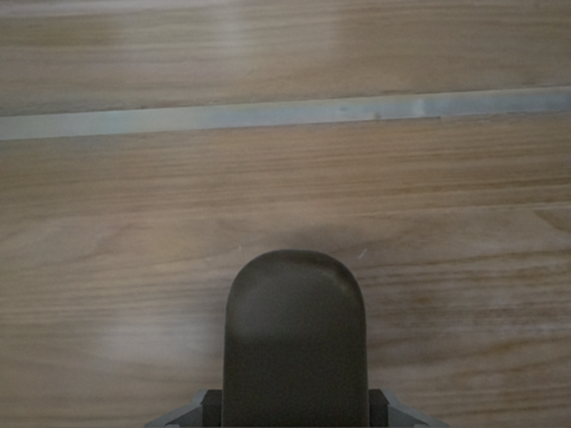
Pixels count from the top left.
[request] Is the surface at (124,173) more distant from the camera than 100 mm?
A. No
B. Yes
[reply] B.
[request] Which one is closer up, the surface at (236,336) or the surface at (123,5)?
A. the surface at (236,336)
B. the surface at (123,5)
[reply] A.
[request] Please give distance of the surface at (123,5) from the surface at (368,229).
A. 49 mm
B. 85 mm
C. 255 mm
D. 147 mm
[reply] C.
